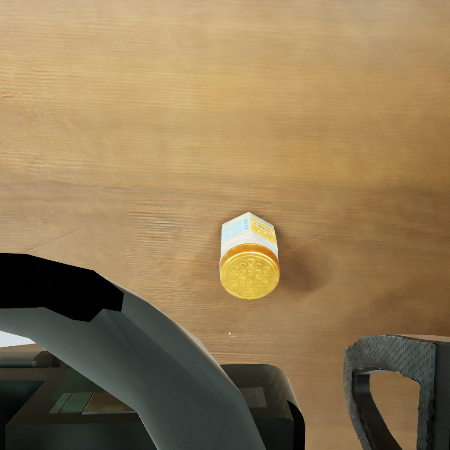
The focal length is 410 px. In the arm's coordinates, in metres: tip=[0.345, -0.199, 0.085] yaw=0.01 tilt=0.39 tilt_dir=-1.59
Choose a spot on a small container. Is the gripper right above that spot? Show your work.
Small container: at (252, 225)
Going straight down, the gripper lands at: (234, 192)
Gap right in the picture ≈ 0.012 m
Gap up in the picture ≈ -0.014 m
Picture right, in the arm's axes = (cos(yaw), sin(yaw)) = (cos(0.01), sin(0.01)) = (1.000, 0.010)
Picture up, in the arm's axes = (-sin(yaw), cos(yaw)) = (-0.010, 1.000)
Move = gap right * picture right + gap up * picture up = 0.012 * (1.000, 0.010) + (-0.014) * (-0.010, 1.000) = (0.012, -0.014) m
Goal = tip + move = (0.345, -0.199) + (0.012, -0.014) = (0.357, -0.213) m
Distance to move = sqrt(0.012^2 + (-0.014)^2) = 0.018 m
Lined up (within 0.02 m)? 0.018 < 0.02, so yes
